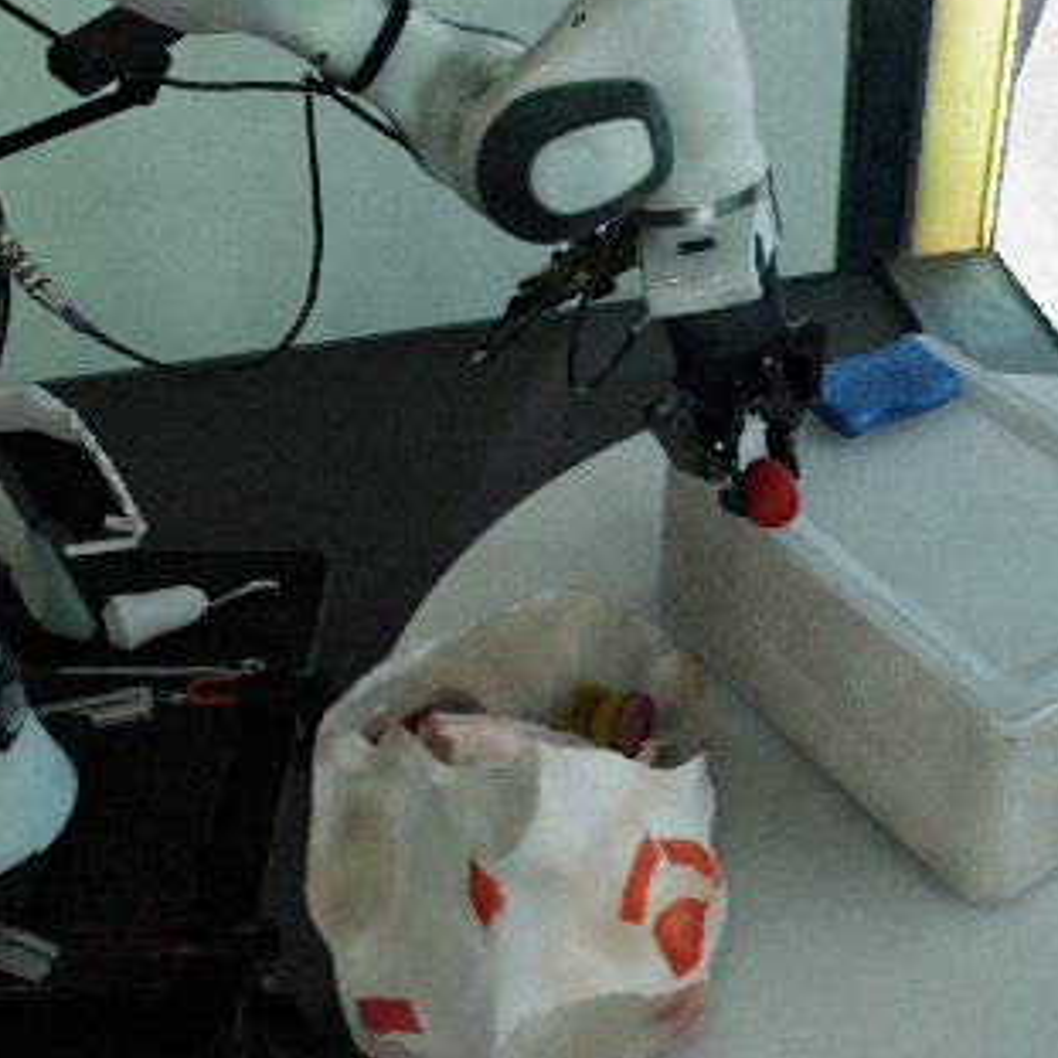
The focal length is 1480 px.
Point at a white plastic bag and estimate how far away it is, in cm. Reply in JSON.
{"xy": [563, 957], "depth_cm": 84.0}
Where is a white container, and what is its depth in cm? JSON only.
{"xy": [988, 634], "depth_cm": 96.2}
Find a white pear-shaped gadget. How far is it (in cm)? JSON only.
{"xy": [178, 610], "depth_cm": 123.0}
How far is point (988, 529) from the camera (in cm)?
104.2
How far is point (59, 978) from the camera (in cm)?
96.9
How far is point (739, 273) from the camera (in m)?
0.81
